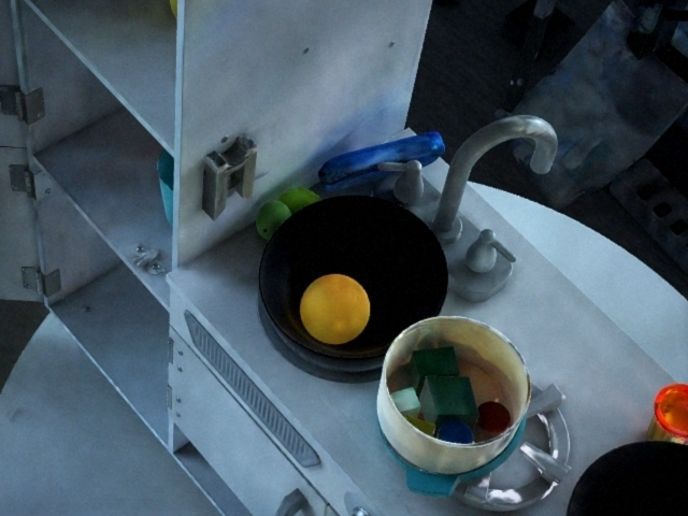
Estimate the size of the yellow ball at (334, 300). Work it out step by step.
True size ~ 6.2 cm
Endpoints: (334, 274), (334, 343)
Apparent size = 343 - 274 = 69 px
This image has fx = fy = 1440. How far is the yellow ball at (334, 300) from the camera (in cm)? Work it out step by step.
Distance from the camera = focal length * true size / apparent size = 1440 * 6.2 / 69 = 129.4 cm
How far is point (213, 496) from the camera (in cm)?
160.2
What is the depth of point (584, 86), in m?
2.906
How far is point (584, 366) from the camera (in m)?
1.309
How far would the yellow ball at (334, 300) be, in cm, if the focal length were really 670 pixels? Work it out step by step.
Distance from the camera = focal length * true size / apparent size = 670 * 6.2 / 69 = 60.2 cm
